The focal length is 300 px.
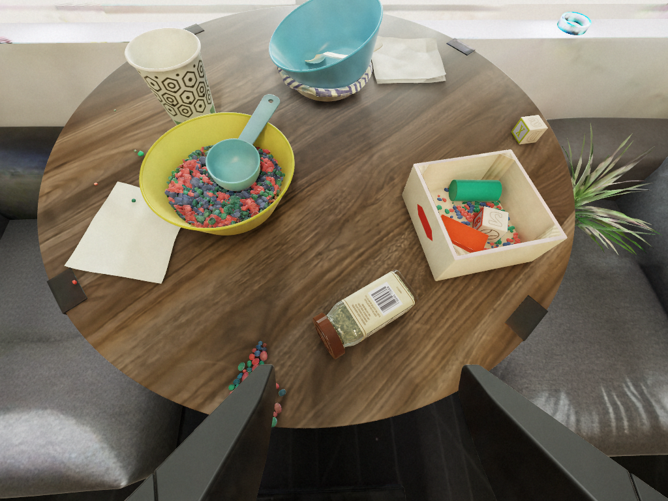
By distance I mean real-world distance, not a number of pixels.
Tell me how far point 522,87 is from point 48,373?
1.884 meters

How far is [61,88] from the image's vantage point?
3.413ft

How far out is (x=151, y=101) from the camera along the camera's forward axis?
489 mm

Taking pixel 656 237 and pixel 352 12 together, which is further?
pixel 656 237

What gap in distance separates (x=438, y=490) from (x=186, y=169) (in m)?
1.373

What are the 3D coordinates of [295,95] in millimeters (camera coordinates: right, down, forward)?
(-66, -262, 505)

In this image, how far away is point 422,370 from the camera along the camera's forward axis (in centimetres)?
31.9

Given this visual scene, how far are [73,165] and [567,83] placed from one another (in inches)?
60.07

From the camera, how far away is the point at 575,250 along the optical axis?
3.587 feet

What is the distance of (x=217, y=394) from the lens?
0.303 meters

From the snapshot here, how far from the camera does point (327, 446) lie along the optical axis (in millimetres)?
1169

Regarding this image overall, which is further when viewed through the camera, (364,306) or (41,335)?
(41,335)

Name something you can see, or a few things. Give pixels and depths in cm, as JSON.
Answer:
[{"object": "potted plant", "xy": [579, 194], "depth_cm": 101.3}, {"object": "paper napkin", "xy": [139, 242], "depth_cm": 37.2}, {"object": "wooden box", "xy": [423, 209], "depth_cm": 36.1}, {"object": "yellow bowl", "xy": [220, 130], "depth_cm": 39.8}, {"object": "block", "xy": [495, 226], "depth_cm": 36.0}, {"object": "white napkin", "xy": [402, 58], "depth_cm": 55.0}]

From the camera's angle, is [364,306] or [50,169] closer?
[364,306]

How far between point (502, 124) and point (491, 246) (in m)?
0.241

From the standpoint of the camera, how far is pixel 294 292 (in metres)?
0.353

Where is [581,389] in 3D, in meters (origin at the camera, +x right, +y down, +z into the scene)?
(0.743, 0.418, 0.899)

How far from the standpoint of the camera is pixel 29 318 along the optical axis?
976 mm
